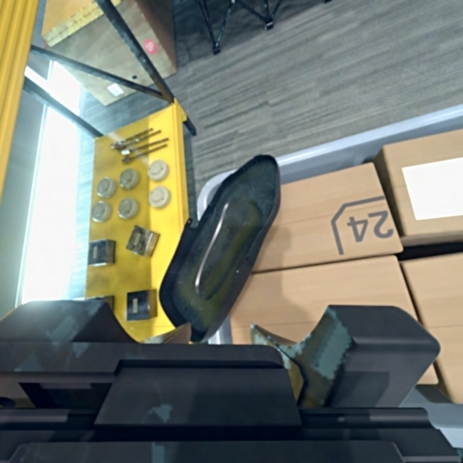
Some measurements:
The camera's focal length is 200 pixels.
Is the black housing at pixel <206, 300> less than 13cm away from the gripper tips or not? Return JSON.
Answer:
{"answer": false}
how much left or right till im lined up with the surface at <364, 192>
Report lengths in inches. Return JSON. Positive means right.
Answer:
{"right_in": 8.5}
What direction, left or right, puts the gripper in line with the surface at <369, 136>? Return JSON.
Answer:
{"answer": "right"}
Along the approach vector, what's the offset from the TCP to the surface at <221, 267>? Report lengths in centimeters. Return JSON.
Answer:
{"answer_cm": 18.3}
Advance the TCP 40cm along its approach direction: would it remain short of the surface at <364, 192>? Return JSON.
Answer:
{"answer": false}
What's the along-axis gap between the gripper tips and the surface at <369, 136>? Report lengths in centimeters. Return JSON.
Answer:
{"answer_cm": 25.4}
